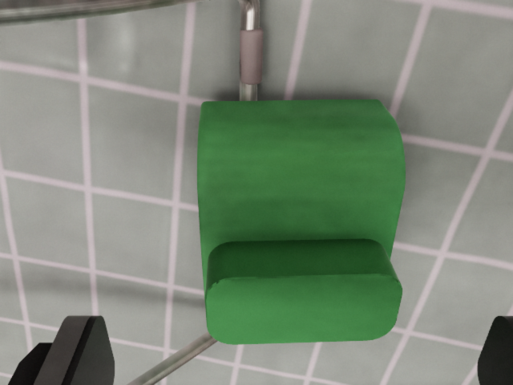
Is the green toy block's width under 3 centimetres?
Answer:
Nope
